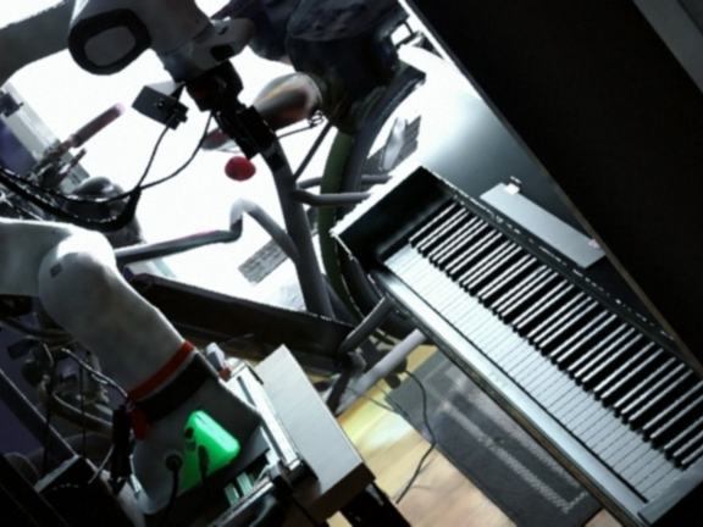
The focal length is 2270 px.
Taking 6.4 m as the threshold, is pixel [313, 430] beyond it from the camera? (Y/N)
Answer: N
Taking 2 m as the threshold, is pixel [508, 388] beyond it from the camera? (Y/N)
Answer: Y
Taking 2 m as the threshold, is pixel [12, 261] beyond it from the camera? (Y/N)
Answer: Y
